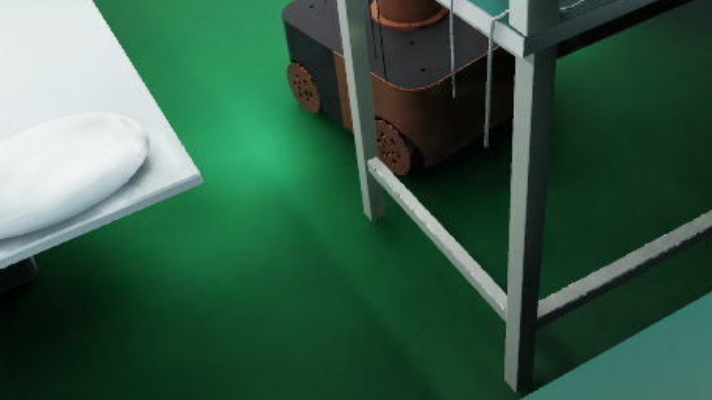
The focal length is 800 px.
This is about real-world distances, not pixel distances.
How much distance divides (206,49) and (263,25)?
195mm

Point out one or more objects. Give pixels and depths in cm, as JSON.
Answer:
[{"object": "white ellipsoid", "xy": [49, 166], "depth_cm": 77.0}]

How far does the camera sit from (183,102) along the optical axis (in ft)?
7.198

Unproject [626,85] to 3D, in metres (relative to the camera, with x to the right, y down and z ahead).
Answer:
(0.681, -0.291, 2.051)

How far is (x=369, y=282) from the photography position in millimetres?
1665

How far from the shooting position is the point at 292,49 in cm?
198.4

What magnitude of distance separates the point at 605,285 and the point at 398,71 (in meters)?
0.637

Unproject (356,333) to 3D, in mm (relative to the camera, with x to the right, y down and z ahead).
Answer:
(0, 258, 1575)

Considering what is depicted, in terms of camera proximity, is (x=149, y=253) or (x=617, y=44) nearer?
(x=149, y=253)

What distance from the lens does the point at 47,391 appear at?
1.542m

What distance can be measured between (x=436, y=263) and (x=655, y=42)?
0.967 metres

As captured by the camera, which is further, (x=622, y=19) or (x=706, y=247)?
(x=706, y=247)

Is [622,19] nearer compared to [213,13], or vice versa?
[622,19]

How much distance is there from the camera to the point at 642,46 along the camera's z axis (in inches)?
85.25

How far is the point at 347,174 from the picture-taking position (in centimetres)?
191.1

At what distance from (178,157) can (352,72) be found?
73.9 centimetres

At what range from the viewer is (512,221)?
3.889ft

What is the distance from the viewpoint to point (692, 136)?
1.889 meters
